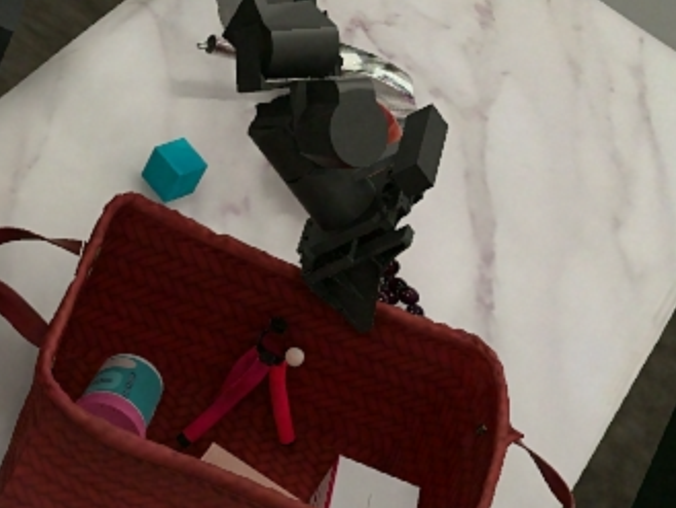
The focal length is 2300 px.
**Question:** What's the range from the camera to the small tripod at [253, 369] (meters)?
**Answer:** 1.96

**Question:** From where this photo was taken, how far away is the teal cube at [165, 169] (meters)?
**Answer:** 2.16

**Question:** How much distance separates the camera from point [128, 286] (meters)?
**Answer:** 1.97

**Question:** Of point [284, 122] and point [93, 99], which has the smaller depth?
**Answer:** point [284, 122]

